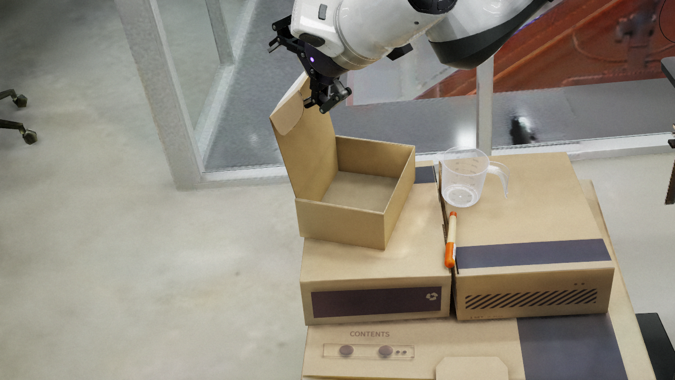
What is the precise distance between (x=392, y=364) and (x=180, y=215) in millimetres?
1562

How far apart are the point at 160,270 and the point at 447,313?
135.8 cm

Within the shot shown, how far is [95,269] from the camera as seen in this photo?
2.297m

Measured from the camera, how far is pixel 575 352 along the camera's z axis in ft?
3.502

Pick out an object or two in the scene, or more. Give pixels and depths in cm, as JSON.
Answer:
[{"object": "clear plastic measuring cup", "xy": [463, 172], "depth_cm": 122.9}, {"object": "small brown cardboard box", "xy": [370, 183], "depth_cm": 127.8}]

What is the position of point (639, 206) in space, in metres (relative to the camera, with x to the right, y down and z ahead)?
(0.990, 0.053, 2.218)

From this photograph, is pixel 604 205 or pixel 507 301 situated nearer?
pixel 507 301

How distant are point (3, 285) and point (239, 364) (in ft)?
3.144

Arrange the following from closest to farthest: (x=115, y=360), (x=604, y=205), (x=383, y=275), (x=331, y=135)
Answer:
(x=383, y=275)
(x=331, y=135)
(x=115, y=360)
(x=604, y=205)

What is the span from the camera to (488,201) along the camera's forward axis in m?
1.208

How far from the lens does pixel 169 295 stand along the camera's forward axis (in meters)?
2.151

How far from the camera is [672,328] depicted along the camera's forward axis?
5.940ft

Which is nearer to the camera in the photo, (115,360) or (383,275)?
(383,275)

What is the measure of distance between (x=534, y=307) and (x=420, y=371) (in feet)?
0.719

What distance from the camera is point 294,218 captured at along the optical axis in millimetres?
2389

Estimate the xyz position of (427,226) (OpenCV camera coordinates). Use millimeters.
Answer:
(157, 64, 1173)

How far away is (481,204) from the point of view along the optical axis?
120.4cm

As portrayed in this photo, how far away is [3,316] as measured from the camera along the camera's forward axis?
216.4 cm
